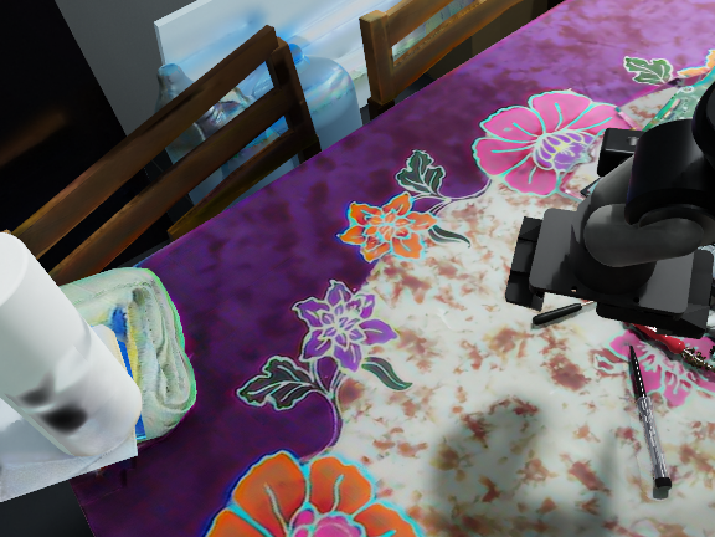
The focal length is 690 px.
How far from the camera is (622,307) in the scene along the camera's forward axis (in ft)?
1.509

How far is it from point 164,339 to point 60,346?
172 millimetres

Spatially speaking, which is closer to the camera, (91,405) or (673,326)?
(673,326)

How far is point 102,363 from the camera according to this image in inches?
22.36

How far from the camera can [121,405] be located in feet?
1.961

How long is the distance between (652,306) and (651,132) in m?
0.128

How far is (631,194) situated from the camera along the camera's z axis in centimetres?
37.2

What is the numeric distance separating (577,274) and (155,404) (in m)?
0.405

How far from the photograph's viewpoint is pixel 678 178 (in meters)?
0.350

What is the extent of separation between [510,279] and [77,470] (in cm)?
40.5

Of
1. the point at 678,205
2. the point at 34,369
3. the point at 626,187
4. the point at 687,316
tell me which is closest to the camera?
the point at 678,205

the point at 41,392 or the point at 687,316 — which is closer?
the point at 687,316

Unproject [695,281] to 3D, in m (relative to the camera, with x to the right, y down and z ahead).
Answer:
(0.235, 0.009, 0.474)

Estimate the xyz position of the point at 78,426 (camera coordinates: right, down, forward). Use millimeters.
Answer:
(-230, 131, 570)

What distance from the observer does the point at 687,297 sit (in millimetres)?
448

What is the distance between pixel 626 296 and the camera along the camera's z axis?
1.500 feet

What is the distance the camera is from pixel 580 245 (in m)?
0.433
